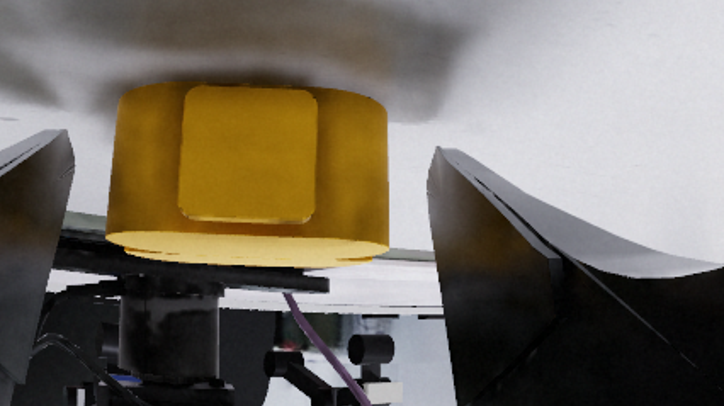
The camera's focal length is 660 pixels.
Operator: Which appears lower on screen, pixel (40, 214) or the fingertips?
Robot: Pixel (40, 214)
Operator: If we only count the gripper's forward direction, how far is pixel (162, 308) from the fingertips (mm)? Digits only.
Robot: 50
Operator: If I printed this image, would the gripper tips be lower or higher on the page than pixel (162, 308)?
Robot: Higher
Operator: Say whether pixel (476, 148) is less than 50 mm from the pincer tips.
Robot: No
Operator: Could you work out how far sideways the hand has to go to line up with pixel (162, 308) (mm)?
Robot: left by 64
